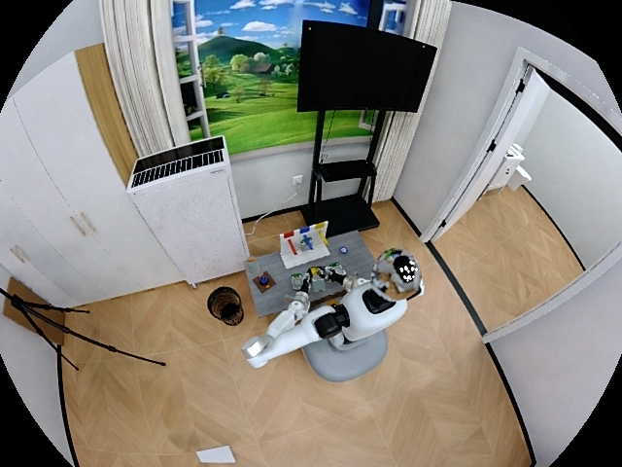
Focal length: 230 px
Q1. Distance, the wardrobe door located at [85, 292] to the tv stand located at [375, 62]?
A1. 2.8 metres

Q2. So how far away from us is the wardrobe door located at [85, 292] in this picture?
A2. 1.2 metres

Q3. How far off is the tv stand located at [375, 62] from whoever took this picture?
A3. 1.1 metres

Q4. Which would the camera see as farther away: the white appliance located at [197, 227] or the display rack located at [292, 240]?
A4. The display rack

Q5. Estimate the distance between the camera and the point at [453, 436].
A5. 1.0 metres

